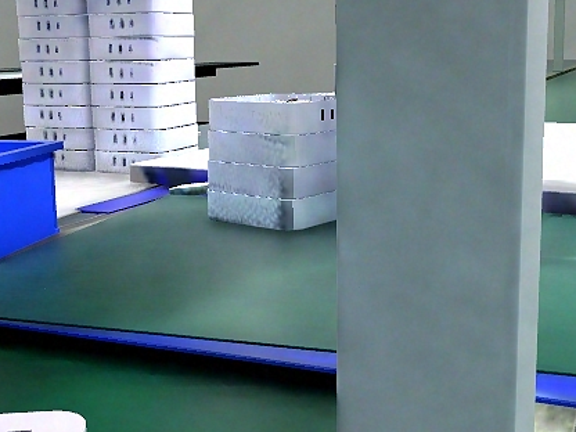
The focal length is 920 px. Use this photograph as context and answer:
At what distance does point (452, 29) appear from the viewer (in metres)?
0.176

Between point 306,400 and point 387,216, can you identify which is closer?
point 387,216

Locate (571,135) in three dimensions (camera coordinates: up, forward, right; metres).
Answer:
(0.104, 1.181, 0.362)

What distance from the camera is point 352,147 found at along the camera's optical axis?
18.8 cm

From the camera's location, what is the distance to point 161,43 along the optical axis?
99.8 centimetres

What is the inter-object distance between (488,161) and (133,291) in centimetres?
38.9

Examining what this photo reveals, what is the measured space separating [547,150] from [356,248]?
2.898 feet

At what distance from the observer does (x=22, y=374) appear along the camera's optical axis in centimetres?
45.7

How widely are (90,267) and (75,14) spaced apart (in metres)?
0.515

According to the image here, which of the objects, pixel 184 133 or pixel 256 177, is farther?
pixel 184 133

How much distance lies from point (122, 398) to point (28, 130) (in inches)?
28.05

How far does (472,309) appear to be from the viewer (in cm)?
18.5

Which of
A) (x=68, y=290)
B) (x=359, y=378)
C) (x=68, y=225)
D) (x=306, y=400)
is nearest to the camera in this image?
(x=359, y=378)

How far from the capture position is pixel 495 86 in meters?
0.175

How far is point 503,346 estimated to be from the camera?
0.184m

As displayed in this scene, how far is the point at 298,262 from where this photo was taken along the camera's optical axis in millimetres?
606

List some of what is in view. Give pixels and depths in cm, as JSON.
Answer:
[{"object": "white plastic casing", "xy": [129, 121], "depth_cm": 102.0}]

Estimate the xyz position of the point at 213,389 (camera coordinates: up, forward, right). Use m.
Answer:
(-0.081, 0.434, -0.035)
